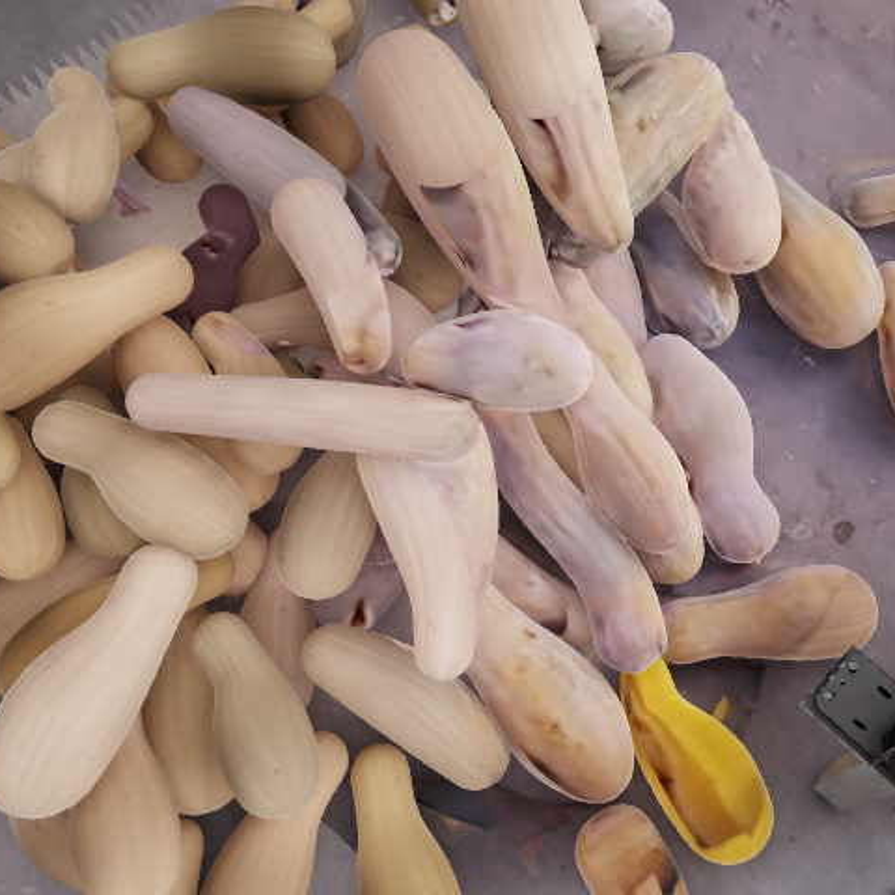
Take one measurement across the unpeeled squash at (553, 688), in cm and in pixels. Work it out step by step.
Actual size ≈ 13.1 cm
Edges: (505, 737), (584, 658)
Size in pixels = √((584 − 505)² + (737 − 658)²) = 112 px
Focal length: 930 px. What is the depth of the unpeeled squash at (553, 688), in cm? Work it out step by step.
Distance from the camera = focal length × actual size ÷ size in pixels = 930 × 13.1 ÷ 112 = 108.8 cm
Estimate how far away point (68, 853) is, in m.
1.05
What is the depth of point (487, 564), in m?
1.02
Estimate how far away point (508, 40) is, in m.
1.19
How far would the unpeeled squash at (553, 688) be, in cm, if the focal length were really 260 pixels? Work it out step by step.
Distance from the camera = focal length × actual size ÷ size in pixels = 260 × 13.1 ÷ 112 = 30.4 cm
